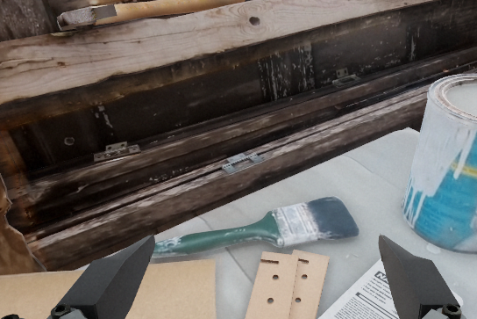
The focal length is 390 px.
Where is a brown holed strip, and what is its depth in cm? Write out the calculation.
Position in the image: (266, 315)
Edge pixels: (250, 298), (290, 304)
Size in pixels = √((290 - 250)² + (304 - 298)²) = 40 px
Physical size ≈ 3.4 cm
Depth = focal length × physical size / size in pixels = 390 × 3.4 / 40 = 33.1 cm
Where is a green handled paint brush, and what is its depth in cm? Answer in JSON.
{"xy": [283, 230], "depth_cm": 37.0}
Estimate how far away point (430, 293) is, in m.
0.128
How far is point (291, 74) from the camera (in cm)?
88.2
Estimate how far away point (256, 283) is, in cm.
32.8
